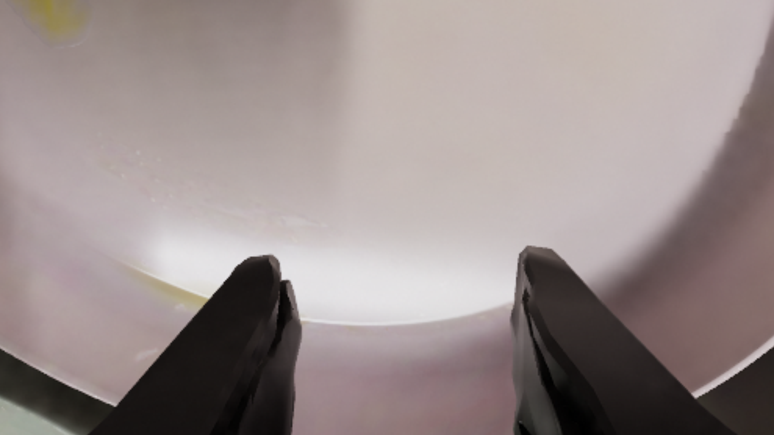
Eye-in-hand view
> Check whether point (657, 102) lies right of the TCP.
yes
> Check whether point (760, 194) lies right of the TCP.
yes
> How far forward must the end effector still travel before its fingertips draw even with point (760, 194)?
4 centimetres forward.
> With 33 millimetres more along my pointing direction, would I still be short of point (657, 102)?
yes
